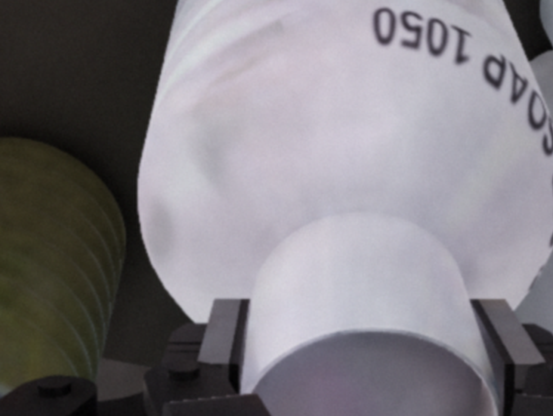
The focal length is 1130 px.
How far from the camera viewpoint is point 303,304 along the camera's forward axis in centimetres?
18.3

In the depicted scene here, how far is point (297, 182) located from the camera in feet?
0.688

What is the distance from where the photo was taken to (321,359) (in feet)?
0.624

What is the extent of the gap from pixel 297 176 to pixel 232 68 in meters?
0.032

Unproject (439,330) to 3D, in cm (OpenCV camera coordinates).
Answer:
(2.5, 1.9, 17.6)

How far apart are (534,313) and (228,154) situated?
141 millimetres

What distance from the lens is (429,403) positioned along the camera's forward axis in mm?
195

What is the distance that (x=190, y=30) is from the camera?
9.84 inches

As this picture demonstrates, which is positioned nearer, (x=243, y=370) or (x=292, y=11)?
(x=243, y=370)

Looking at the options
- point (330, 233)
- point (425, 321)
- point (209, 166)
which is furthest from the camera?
point (209, 166)

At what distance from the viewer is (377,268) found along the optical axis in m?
0.187

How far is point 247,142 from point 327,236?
1.10 inches

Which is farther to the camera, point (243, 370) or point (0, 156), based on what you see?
point (0, 156)

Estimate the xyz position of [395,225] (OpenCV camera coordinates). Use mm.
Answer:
(21, 3, 201)

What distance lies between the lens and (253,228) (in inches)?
8.43

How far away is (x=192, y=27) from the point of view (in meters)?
0.249

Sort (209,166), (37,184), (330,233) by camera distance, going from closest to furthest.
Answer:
(330,233) → (209,166) → (37,184)

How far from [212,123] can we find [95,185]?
21.0 centimetres

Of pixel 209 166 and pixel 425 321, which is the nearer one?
pixel 425 321

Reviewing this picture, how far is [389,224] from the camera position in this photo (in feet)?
0.658

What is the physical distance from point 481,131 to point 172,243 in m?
0.067

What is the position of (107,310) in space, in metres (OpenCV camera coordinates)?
(-0.060, 0.036, 0.400)
